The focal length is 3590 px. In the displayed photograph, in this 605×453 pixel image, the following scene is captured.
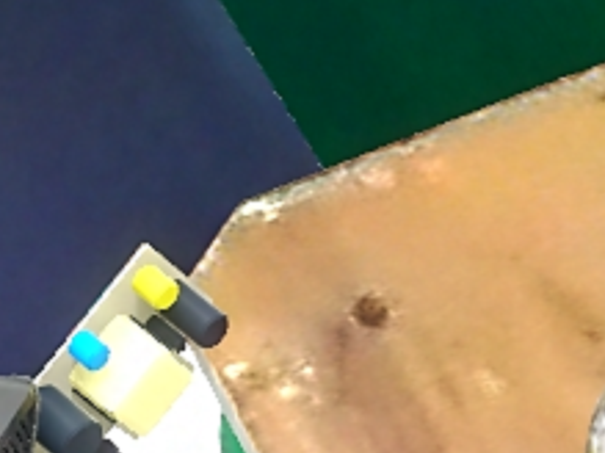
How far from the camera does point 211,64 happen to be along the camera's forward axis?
1.12 metres

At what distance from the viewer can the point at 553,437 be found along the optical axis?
37.28 inches

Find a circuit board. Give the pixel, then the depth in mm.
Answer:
(122, 388), 747 mm

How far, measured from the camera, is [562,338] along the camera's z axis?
3.170 feet

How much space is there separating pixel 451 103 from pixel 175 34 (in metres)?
0.09

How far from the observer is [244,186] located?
1097mm

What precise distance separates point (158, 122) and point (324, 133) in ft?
0.17

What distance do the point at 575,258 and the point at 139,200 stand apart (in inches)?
6.50

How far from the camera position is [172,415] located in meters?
1.04

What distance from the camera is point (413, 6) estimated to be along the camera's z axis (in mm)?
1151

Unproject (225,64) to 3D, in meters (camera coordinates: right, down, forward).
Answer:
(-0.024, -0.051, 1.125)

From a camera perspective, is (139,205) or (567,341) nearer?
(567,341)

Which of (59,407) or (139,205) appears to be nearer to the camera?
(59,407)

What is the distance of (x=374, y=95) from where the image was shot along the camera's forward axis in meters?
1.13

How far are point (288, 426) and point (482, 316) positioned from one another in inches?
2.54

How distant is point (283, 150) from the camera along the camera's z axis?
1106 millimetres

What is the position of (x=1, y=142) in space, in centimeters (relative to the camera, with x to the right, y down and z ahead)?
(-9.2, -2.6, 110.0)

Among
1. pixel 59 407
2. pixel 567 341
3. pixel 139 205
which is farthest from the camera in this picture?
pixel 139 205
